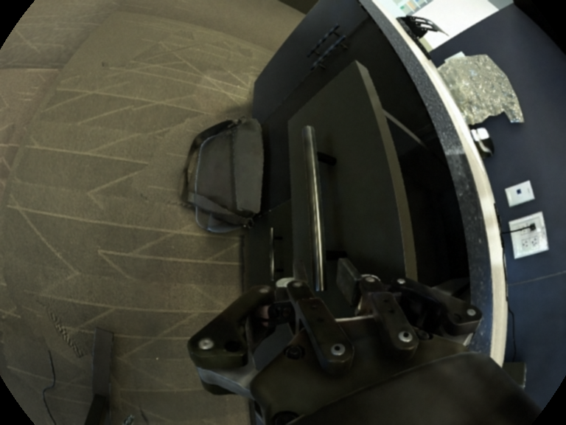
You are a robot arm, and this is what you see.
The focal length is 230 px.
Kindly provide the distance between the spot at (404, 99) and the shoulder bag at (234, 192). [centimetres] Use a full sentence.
The Euclidean distance from the spot at (404, 99) to the shoulder bag at (234, 192) measures 59.9 cm.
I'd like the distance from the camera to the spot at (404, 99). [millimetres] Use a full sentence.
The z-distance from the camera to the spot at (404, 99) is 351 mm.
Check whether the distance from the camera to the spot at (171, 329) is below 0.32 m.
No.
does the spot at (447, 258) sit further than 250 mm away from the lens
Yes.
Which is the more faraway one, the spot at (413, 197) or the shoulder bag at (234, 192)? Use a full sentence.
Depth comparison of the spot at (413, 197) and the shoulder bag at (234, 192): the farther is the shoulder bag at (234, 192).
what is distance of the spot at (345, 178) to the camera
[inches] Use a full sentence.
The spot at (345, 178) has a depth from the camera of 8.1 in.
